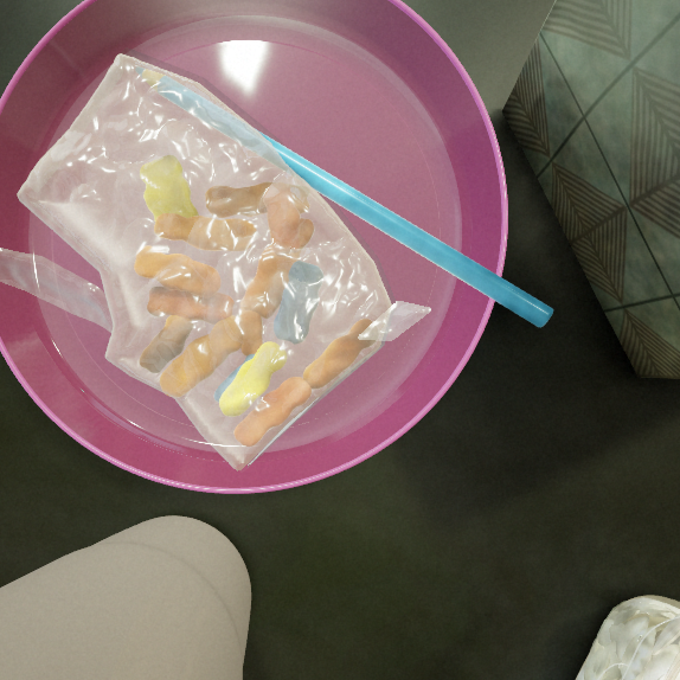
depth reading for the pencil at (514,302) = 18 centimeters.
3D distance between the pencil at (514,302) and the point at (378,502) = 9 centimeters.
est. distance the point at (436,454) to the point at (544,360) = 5 centimeters.
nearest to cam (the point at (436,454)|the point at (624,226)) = The point at (624,226).
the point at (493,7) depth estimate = 22 centimeters.
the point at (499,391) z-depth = 21 centimeters.
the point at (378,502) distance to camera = 20 centimeters.
